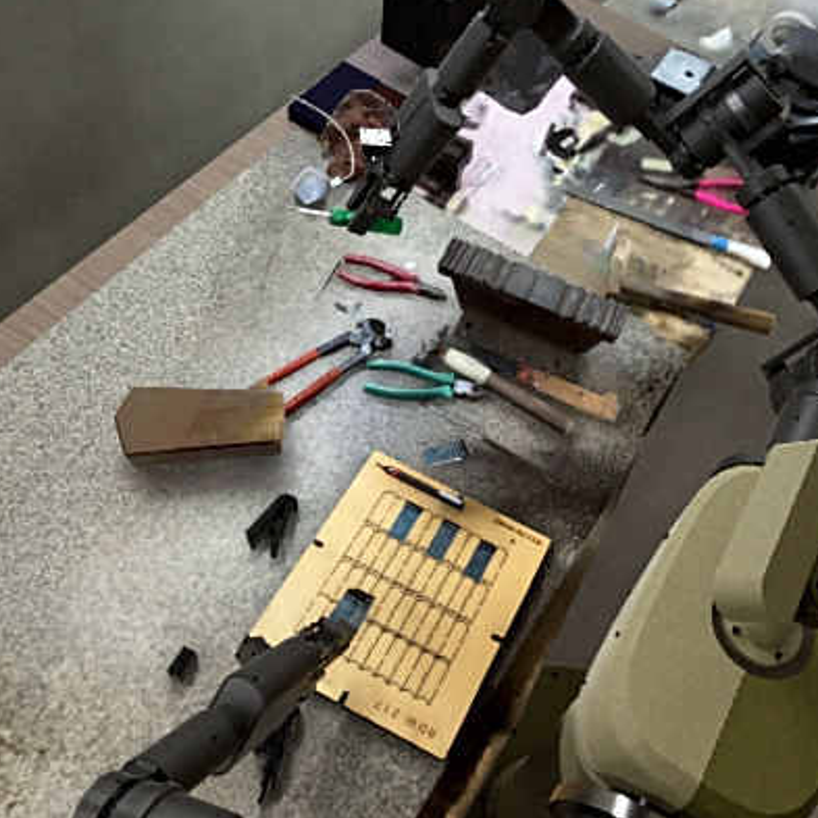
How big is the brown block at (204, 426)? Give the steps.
Physical span ≈ 18.8 cm
Edge pixels: (116, 426), (285, 426)
Apparent span = 285 − 116 = 169 px
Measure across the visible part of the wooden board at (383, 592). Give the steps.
Physical span ≈ 25.0 cm
Edge pixels: (306, 552), (496, 651)
Apparent span = √((496 − 306)² + (651 − 552)²) = 214 px
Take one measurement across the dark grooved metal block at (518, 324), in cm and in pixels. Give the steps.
Physical span ≈ 13.4 cm
Edge pixels: (506, 355), (540, 270)
Apparent span = √((540 − 506)² + (355 − 270)²) = 92 px
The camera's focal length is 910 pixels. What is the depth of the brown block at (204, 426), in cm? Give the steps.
Depth = focal length × physical span ÷ apparent span = 910 × 18.8 ÷ 169 = 101.2 cm
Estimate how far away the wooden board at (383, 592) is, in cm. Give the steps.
Depth = focal length × physical span ÷ apparent span = 910 × 25.0 ÷ 214 = 106.3 cm
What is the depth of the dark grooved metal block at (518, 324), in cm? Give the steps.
Depth = focal length × physical span ÷ apparent span = 910 × 13.4 ÷ 92 = 132.5 cm
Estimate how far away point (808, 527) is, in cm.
64.5
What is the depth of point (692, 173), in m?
1.079
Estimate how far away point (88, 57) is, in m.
1.664
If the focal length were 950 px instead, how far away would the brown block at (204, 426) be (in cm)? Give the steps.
Depth = focal length × physical span ÷ apparent span = 950 × 18.8 ÷ 169 = 105.7 cm
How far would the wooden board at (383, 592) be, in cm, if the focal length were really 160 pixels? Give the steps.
Depth = focal length × physical span ÷ apparent span = 160 × 25.0 ÷ 214 = 18.7 cm
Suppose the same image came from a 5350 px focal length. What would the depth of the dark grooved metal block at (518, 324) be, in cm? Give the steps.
Depth = focal length × physical span ÷ apparent span = 5350 × 13.4 ÷ 92 = 779.2 cm
